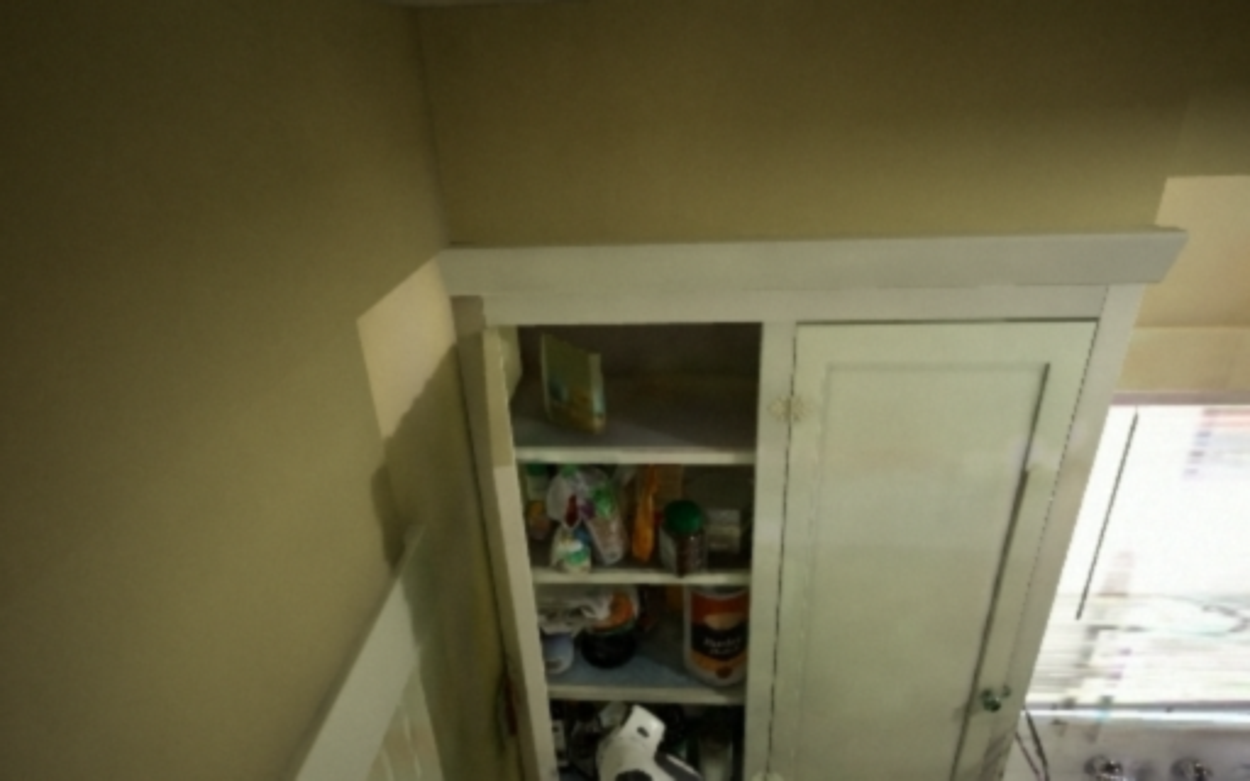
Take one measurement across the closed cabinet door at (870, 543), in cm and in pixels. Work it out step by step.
Physical size ~ 40.2 cm
Edges: (781, 538), (1037, 555)
Size in pixels = sqrt((1037 - 781)**2 + (555 - 538)**2) = 257 px
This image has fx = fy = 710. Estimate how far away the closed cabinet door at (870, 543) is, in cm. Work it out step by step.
Distance = focal length * physical size / size in pixels = 710 * 40.2 / 257 = 111.1 cm
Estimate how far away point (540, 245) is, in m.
0.947
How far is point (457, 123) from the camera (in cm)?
91.4
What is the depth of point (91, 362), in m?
0.385
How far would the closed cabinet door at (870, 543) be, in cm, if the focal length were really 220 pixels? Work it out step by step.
Distance = focal length * physical size / size in pixels = 220 * 40.2 / 257 = 34.4 cm
